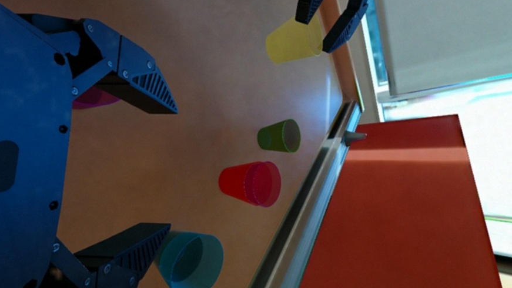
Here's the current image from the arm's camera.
Weighing the yellow plastic cup at (301, 46) against the green plastic cup at (290, 140), the one closer to the hand is the yellow plastic cup.
The blue plastic cup at (189, 277) has a depth from the camera of 0.286 m.
Reaching the pink plastic cup at (265, 173) means the fingers travel 0.097 m right, 0.010 m down and 0.188 m forward.
In its own frame, the gripper should go toward the red plastic cup at (233, 188) by 0.040 m right and 0.036 m down.
